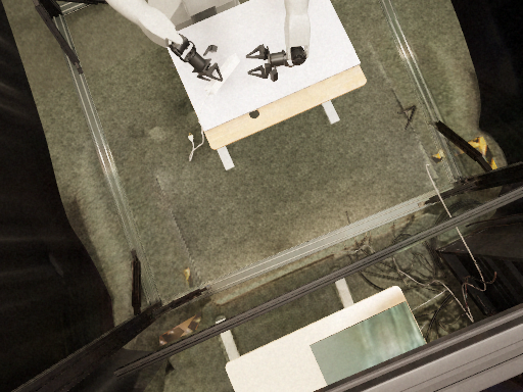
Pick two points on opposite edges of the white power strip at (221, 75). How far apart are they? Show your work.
Actual span ≈ 21.2 cm
Edge pixels: (207, 94), (236, 56)
Span in pixels = sqrt((236 - 207)^2 + (94 - 56)^2) = 48 px
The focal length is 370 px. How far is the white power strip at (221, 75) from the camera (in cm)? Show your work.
Distance = focal length * actual span / span in pixels = 370 * 21.2 / 48 = 163.4 cm
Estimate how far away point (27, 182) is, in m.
2.104
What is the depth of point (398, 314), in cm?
154.3
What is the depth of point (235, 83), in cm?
175.1
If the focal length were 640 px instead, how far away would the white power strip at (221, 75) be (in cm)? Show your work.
Distance = focal length * actual span / span in pixels = 640 * 21.2 / 48 = 282.7 cm
